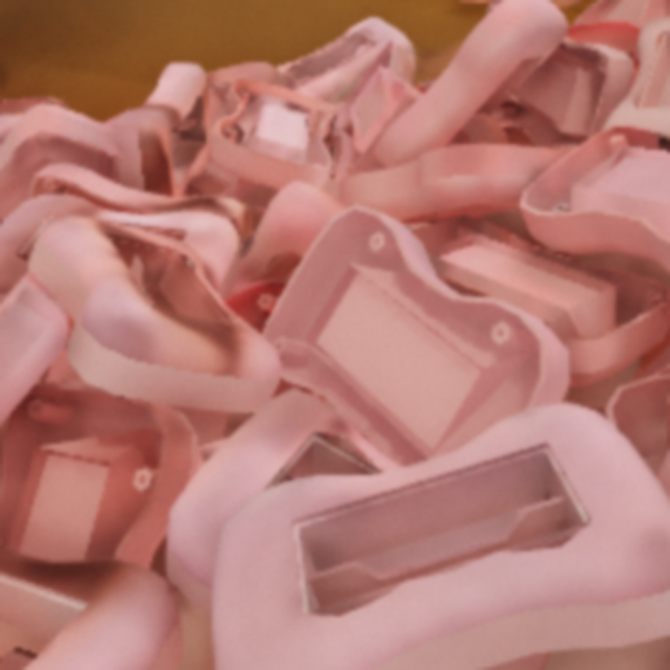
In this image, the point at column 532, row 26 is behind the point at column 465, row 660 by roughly 13.5cm.
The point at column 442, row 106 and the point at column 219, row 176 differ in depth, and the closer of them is the point at column 442, row 106.
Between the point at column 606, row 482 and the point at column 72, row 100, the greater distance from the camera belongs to the point at column 72, row 100.
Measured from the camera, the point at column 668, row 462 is 18.8cm away.
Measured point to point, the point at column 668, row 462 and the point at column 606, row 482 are 2.7cm apart.
